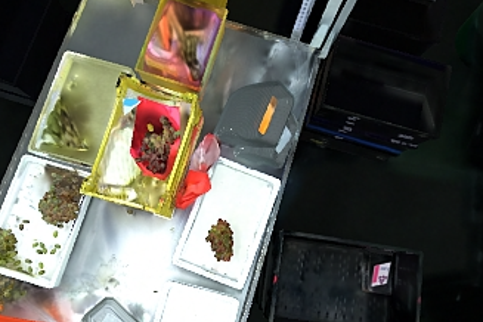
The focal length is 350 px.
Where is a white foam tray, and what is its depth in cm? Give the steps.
Location: (235, 200)
Edge pixels: (206, 275), (248, 168)
Apparent span = √((248 − 206)² + (275 − 168)²) = 115 px
Actual span ≈ 46.0 cm
Distance from the camera = focal length × actual span / apparent span = 350 × 46.0 / 115 = 140.0 cm
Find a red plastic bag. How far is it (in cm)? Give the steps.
Location: (194, 188)
Edge pixels: (187, 206), (202, 173)
Apparent span = √((202 − 187)² + (206 − 173)²) = 36 px
Actual span ≈ 14.8 cm
Distance from the camera = focal length × actual span / apparent span = 350 × 14.8 / 36 = 143.9 cm
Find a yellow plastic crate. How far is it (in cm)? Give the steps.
Location: (124, 83)
Edge pixels: (104, 133), (183, 158)
Apparent span = √((183 − 104)² + (158 − 133)²) = 83 px
Actual span ≈ 28.9 cm
Distance from the camera = focal length × actual span / apparent span = 350 × 28.9 / 83 = 121.9 cm
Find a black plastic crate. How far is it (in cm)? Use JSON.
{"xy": [306, 275], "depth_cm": 159.8}
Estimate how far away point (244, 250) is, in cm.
141.1
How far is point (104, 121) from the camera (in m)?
1.47
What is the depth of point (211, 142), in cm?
137.8
